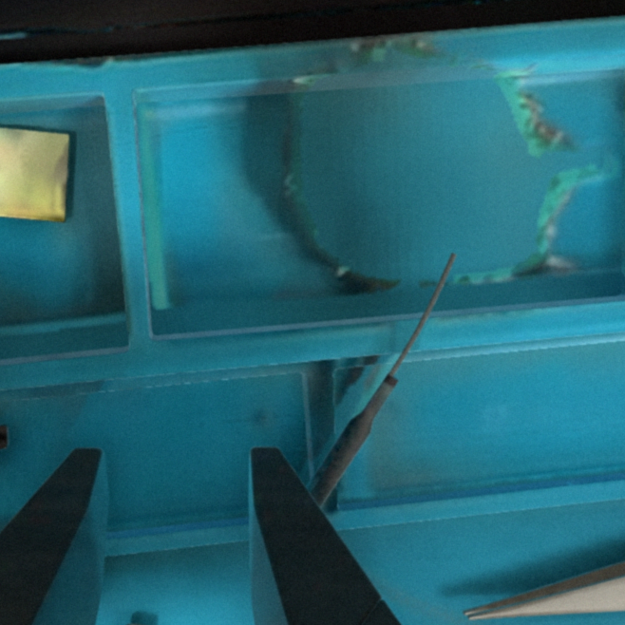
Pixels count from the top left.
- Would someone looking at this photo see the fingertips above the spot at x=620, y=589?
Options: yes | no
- yes
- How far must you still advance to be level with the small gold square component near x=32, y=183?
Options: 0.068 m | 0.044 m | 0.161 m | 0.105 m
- 0.044 m
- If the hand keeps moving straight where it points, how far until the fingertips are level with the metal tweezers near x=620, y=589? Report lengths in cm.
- 1.0 cm
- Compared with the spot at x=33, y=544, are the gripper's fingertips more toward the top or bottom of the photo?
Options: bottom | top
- top
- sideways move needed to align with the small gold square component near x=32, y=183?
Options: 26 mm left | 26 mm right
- 26 mm left
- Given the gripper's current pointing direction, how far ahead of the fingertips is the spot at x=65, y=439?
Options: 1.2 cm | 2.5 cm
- 2.5 cm
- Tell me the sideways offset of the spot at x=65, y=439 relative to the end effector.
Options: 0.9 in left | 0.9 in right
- 0.9 in left
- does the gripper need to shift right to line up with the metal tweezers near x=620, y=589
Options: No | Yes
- Yes
